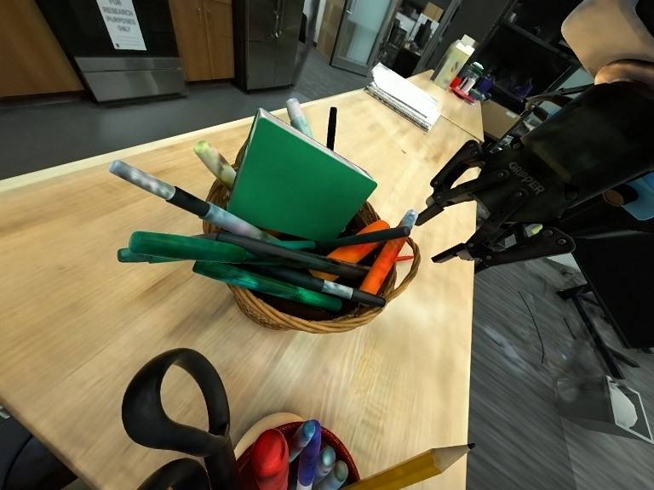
Straight-line distance, the brown wicker basket at pixel (336,324) to the green notebook at pixel (287,169) (mm)? Leave out the unit.
Answer: 109
Measured from the camera, is the purple pen at pixel (306,463) farther than the spot at pixel (424,148)? Yes or no?
Answer: no
Say the depth of the green marker at pixel (248,278). Report lengths in mm. Leave out the unit.
Answer: 119
Give me the range from the camera to the yellow pencil at pixel (413,473). Report lengths in mm. Leave out the unit.
Answer: 91
Can you tell me whether the green notebook at pixel (287,169) or the black scissors at pixel (145,418) is closer to the camera?
Answer: black scissors
Distance of the spot at pixel (589,104) from the lens (mm)? Leave out the unit.
Answer: 135
